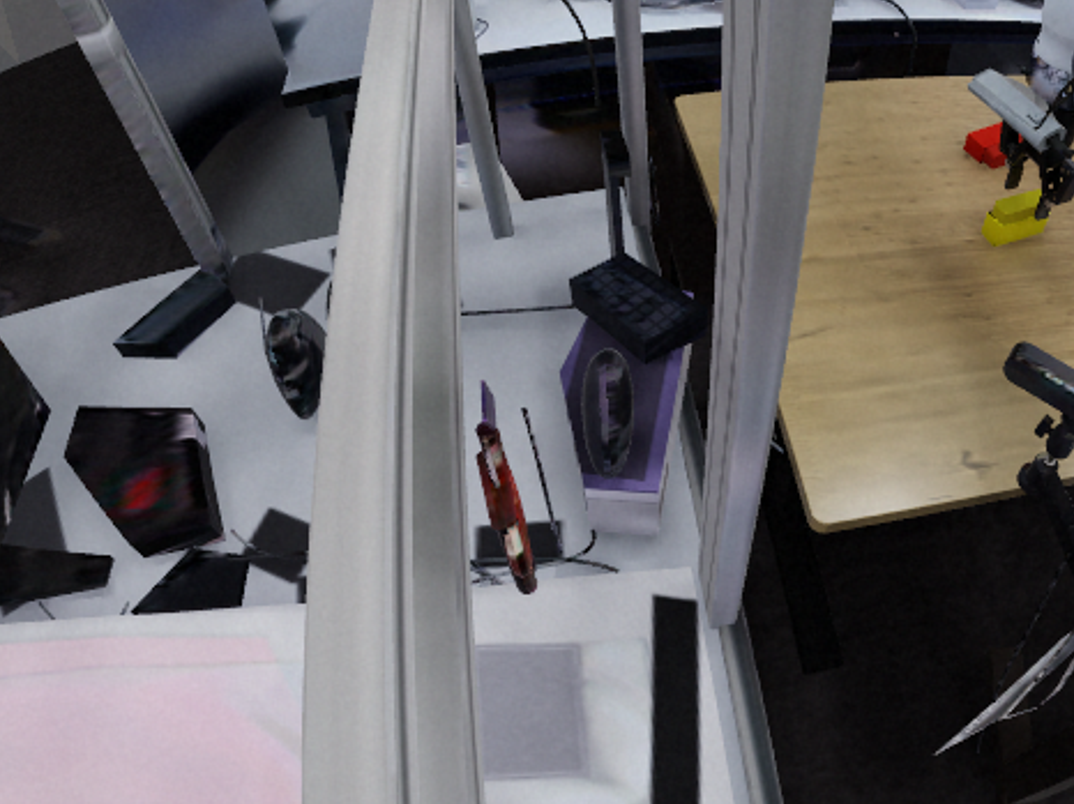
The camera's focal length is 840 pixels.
Measured end to end, the black box located at (x=611, y=300) is approximately 14.8 cm.
The span of the black box located at (x=611, y=300) from edge to edge is 9.0 cm.
